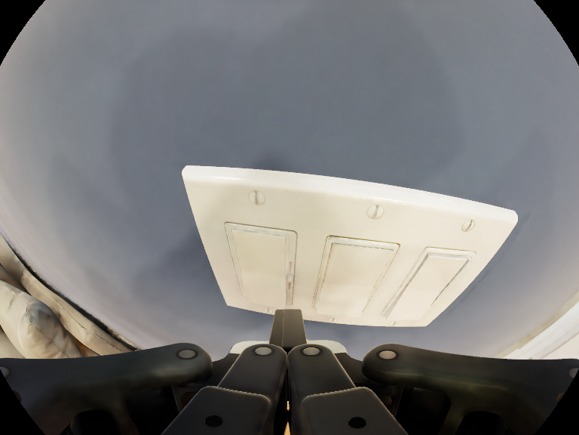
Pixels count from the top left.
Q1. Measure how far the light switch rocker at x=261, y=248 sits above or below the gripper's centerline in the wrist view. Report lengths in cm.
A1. 3.7 up

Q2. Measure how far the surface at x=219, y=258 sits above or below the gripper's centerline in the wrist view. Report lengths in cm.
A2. 3.0 up

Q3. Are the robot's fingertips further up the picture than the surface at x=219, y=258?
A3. no

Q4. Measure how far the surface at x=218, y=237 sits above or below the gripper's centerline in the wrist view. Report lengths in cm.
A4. 4.2 up

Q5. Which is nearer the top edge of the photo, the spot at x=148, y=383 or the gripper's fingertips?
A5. the gripper's fingertips

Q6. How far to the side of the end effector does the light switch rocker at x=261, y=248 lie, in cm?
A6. 1.3 left

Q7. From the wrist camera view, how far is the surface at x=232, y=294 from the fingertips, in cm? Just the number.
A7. 6.4

